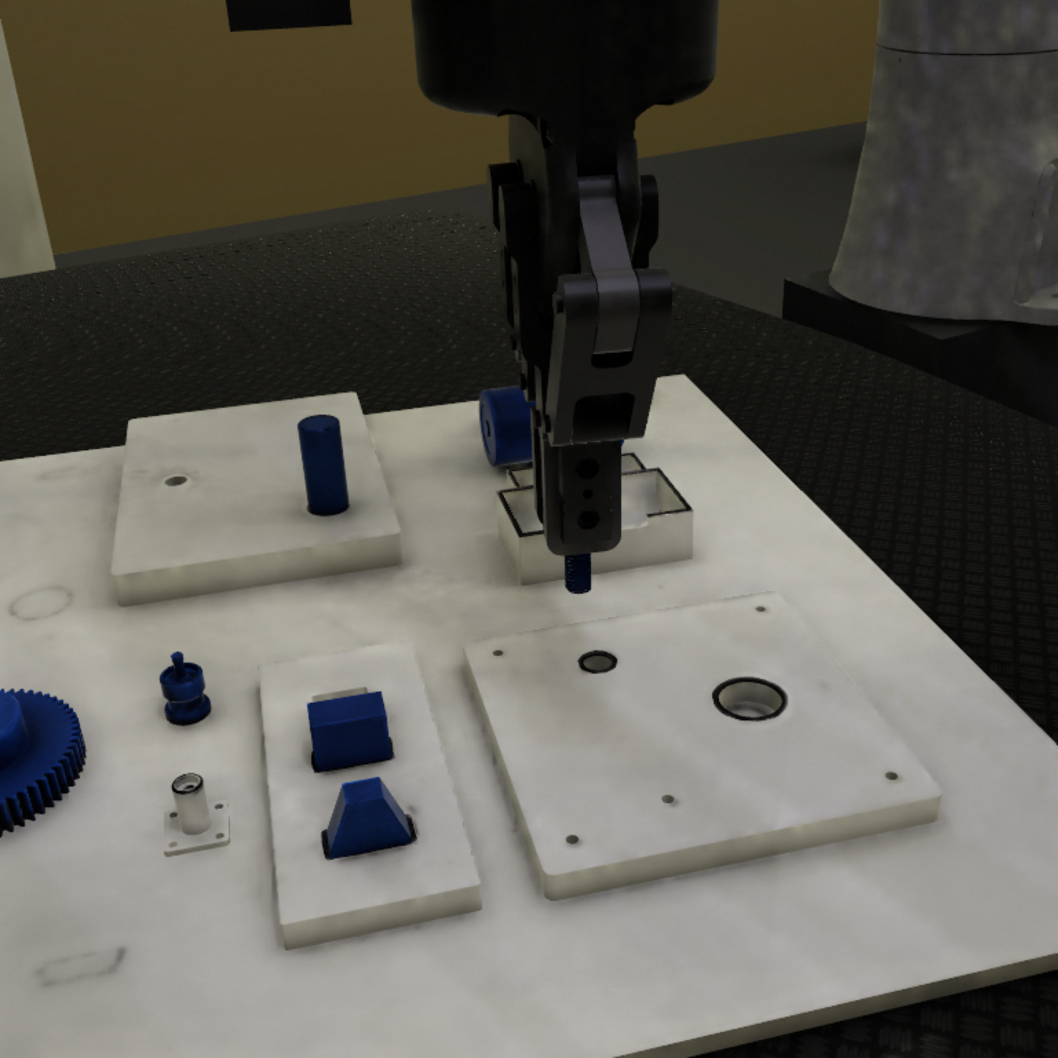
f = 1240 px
<question>What's the grasp width for the blue block located at (356, 807)?</question>
<answer>Approximately 0.019 meters.</answer>
<question>Does the small blue flanged cylinder located at (182, 700) have a width larger than 0.026 meters? Return a boolean.</question>
<answer>false</answer>
<question>Tell me how wide the blue upright peg located at (320, 427) is.</question>
<answer>My estimate is 0.016 meters.</answer>
<question>Please tell me how long the small blue flanged cylinder located at (182, 700) is.</question>
<answer>It measures roughly 0.023 meters.</answer>
<question>How long is the blue upright peg located at (320, 427) in actual size?</question>
<answer>around 0.039 meters</answer>
<question>which of the small blue flanged cylinder located at (182, 700) and the blue upright peg located at (320, 427) does the camera see from farther away</question>
<answer>The blue upright peg.</answer>
